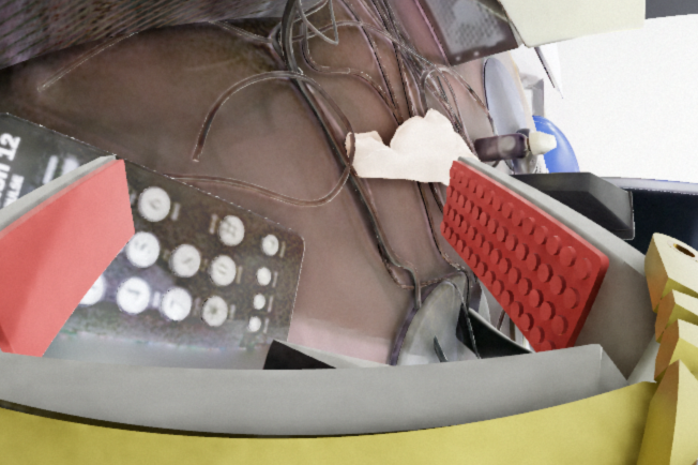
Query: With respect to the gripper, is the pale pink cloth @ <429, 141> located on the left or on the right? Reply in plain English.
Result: I'd say right.
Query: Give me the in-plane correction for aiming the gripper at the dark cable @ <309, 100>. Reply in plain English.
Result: Move the gripper 1.8 cm right and 1.3 cm up.
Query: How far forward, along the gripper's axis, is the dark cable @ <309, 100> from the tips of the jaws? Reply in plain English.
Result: 18.4 cm in the pointing direction.
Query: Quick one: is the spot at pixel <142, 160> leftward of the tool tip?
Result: yep
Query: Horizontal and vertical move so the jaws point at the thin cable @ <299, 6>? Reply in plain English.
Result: Approximately 0.8 cm right and 7.4 cm up.
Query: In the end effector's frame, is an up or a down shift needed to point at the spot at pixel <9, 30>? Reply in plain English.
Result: In the gripper's own frame, the vertical direction toward the spot at pixel <9, 30> is up.
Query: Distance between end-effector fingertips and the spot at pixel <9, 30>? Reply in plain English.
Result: About 15.3 cm.
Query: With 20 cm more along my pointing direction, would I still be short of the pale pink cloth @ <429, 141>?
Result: yep
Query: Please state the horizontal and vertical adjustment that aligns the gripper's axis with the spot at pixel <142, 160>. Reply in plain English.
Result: In the end effector's frame, pointing the fingers straight at the spot at pixel <142, 160> calls for a shift of 8.3 cm left and 1.0 cm down.
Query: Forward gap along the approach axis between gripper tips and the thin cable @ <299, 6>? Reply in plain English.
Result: Approx. 12.0 cm.
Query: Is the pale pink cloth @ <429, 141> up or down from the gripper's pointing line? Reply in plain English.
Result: To aim directly at the pale pink cloth @ <429, 141>, the end effector must shift, in its own frame, down.
